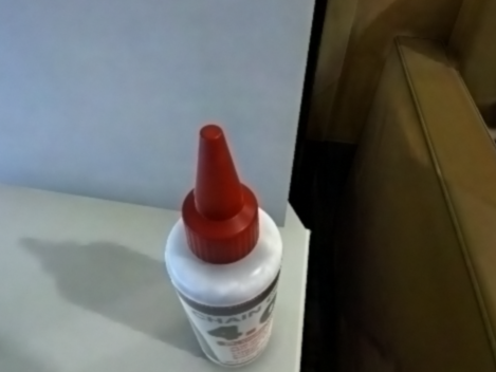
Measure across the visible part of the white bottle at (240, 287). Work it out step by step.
Actual size: about 3.5 cm
Opposite edges: (178, 296), (278, 282)
Apparent size = sqrt((278 - 178)^2 + (296 - 282)^2) = 101 px
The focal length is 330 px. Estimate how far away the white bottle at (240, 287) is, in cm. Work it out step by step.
Depth = focal length * actual size / apparent size = 330 * 3.5 / 101 = 11.4 cm
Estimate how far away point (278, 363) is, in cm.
18.3
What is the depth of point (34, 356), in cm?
17.8
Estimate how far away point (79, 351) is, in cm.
18.1
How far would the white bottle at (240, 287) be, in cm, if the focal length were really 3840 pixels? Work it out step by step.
Depth = focal length * actual size / apparent size = 3840 * 3.5 / 101 = 133.1 cm
